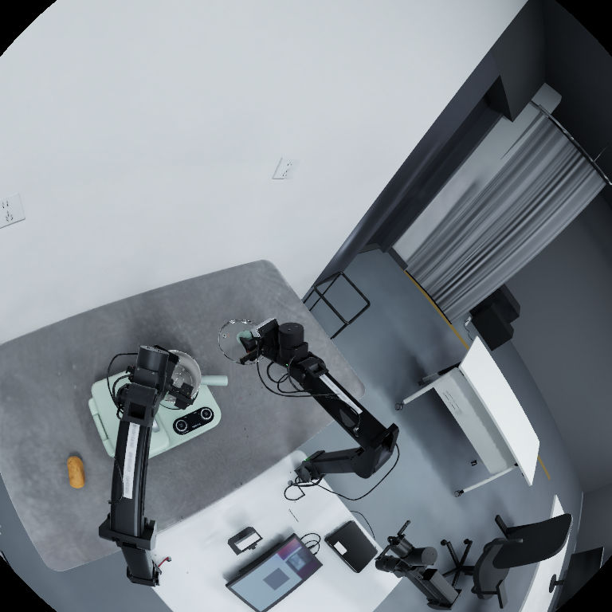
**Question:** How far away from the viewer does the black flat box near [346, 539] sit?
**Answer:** About 0.669 m.

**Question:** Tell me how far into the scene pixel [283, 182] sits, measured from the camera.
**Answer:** About 0.925 m.

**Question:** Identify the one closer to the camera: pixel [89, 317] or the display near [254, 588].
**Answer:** The display near [254, 588].

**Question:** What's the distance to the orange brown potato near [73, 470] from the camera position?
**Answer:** About 0.450 m.

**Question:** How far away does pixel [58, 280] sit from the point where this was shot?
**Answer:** About 0.589 m.

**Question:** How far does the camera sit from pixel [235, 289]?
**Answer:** About 1.124 m.

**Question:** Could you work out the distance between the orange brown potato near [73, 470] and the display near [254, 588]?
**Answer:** About 0.603 m.

